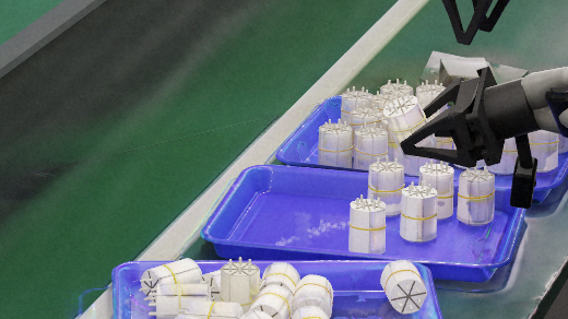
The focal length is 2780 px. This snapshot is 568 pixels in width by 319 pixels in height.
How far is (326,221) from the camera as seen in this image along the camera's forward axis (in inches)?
123.87

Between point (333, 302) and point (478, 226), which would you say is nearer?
point (333, 302)

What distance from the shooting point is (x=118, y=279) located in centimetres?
291.3

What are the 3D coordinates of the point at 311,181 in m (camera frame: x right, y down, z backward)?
(0.032, 0.026, -3.234)

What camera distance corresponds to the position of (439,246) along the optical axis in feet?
10.112

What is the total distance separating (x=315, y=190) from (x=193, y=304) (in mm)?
445

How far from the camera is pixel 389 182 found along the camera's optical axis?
10.316 ft

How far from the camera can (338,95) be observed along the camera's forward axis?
3491mm

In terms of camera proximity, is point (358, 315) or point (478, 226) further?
point (478, 226)

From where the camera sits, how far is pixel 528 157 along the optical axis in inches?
114.55

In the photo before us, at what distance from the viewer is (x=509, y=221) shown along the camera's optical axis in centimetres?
316.7

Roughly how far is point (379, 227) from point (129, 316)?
0.323m

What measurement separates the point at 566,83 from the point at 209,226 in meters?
0.469

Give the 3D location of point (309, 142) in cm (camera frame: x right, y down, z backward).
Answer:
(3.1, -2.1, -337.9)

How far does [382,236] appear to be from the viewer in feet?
9.979

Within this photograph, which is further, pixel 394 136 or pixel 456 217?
pixel 456 217

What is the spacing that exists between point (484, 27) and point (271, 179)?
0.336m

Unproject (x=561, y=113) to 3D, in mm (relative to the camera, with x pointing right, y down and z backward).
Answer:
(282, -47, -2816)

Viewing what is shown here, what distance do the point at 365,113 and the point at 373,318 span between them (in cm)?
49.6

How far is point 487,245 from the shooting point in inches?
121.88
